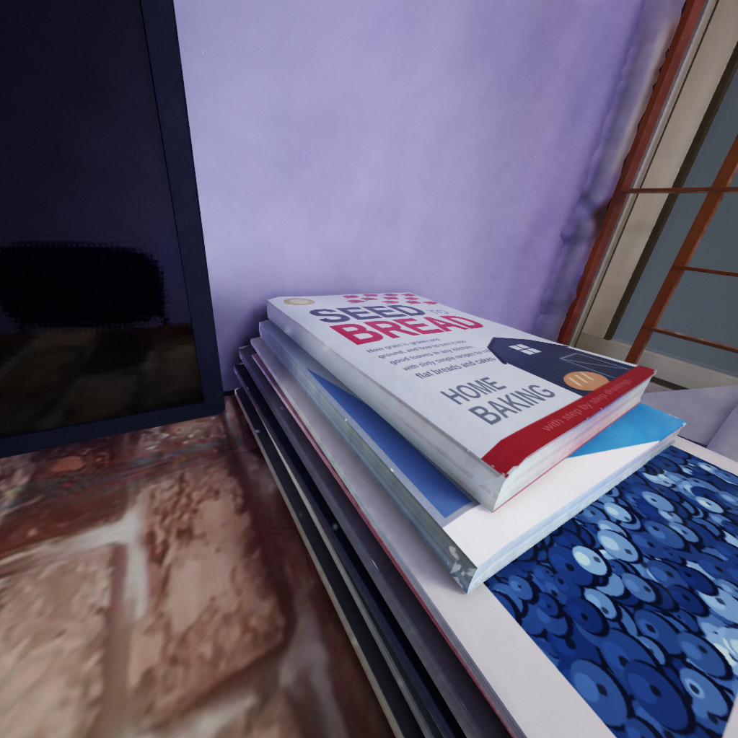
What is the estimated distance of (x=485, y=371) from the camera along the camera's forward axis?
0.502ft

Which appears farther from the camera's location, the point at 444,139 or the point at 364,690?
the point at 444,139

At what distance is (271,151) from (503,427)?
0.245 meters

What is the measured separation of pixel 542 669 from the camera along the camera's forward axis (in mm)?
77

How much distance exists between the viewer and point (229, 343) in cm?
26.7

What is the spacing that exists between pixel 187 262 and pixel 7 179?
2.18 inches

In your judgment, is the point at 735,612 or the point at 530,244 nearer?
the point at 735,612

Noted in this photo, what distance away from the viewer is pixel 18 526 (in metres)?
0.148

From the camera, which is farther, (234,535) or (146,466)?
(146,466)

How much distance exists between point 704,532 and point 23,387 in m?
0.279

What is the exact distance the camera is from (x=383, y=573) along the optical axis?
0.351ft

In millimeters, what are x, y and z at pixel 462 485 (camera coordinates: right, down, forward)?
(33, 41, 108)

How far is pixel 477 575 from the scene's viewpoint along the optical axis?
0.291 feet

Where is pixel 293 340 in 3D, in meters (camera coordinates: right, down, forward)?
(-0.053, -0.020, 0.219)

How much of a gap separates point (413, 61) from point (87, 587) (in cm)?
39.4

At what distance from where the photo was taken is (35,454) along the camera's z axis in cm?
18.9

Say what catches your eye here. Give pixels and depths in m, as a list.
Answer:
- book [491,545]: 0.090 m
- paperback [530,418]: 0.117 m

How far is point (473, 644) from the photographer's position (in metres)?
0.081
